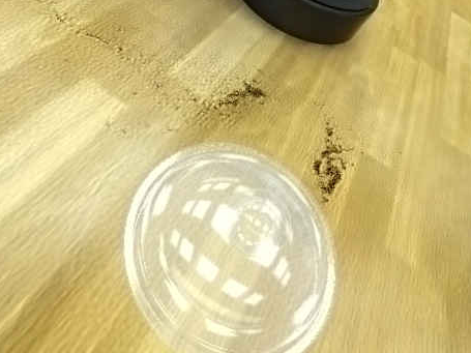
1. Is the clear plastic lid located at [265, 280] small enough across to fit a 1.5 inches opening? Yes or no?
No.
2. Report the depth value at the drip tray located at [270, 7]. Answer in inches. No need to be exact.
10
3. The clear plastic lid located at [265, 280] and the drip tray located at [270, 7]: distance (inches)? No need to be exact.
7
